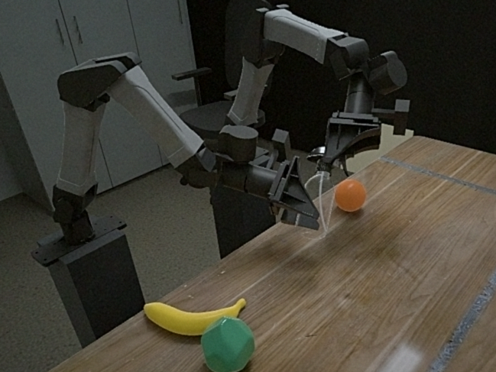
true width of the green faceted block:
7.6 cm
camera-nearest of the orange ball and the yellow toy banana:
the yellow toy banana
real distance the yellow toy banana at (175, 318) to the green faceted block at (226, 338):
14.0 cm
